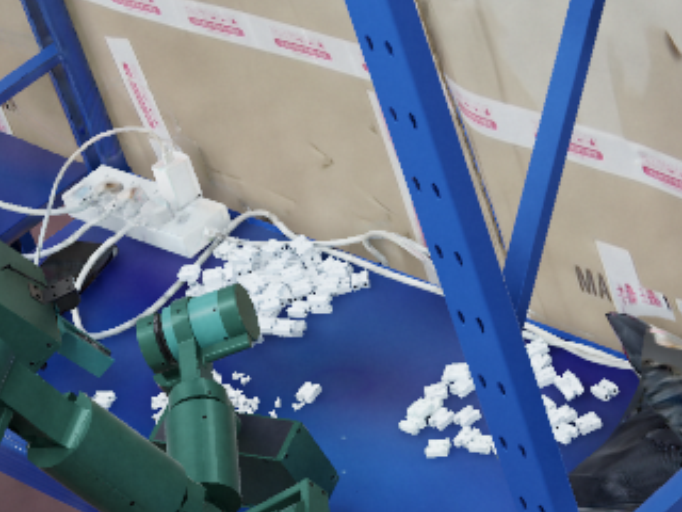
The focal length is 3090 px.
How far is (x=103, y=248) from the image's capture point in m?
3.364

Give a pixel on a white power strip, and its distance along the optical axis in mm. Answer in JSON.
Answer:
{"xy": [190, 233], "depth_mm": 3347}

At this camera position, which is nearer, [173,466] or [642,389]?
[173,466]

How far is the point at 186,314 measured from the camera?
2.640 metres

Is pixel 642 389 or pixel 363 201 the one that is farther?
pixel 363 201

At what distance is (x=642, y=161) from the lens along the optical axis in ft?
9.115

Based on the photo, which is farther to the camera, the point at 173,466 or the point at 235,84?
the point at 235,84

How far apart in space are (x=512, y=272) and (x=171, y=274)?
1066 millimetres

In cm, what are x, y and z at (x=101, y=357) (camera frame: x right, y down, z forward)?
(-24.4, 10.3, 313.4)

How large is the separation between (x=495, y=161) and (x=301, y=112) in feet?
1.077

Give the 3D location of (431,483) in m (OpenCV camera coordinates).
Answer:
(0.085, 0.214, 2.907)

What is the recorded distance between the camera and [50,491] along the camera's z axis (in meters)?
3.155

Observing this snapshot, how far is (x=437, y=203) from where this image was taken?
2239mm

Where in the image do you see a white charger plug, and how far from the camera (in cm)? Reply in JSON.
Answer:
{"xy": [182, 193], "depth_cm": 337.9}

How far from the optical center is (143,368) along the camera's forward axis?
3.208m

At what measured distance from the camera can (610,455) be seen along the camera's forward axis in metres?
2.843

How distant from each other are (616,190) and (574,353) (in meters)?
0.228

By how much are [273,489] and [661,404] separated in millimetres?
357

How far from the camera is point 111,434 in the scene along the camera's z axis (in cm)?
232.5
